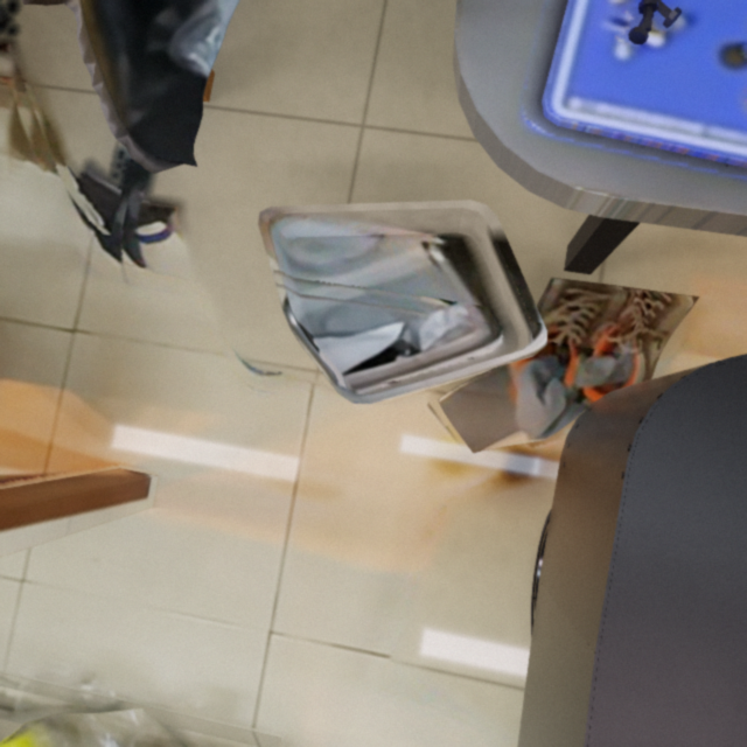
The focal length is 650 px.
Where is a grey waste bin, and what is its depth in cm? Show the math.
Position in the image: (365, 297)
Edge pixels: (284, 317), (512, 250)
Size in pixels = √((512 − 284)² + (317 − 250)²) = 238 px
Actual size ≈ 24.7 cm
Distance = focal length × actual size ÷ size in pixels = 650 × 24.7 ÷ 238 = 67.5 cm
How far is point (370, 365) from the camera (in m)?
0.734
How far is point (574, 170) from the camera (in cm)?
23.5
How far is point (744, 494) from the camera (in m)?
0.534
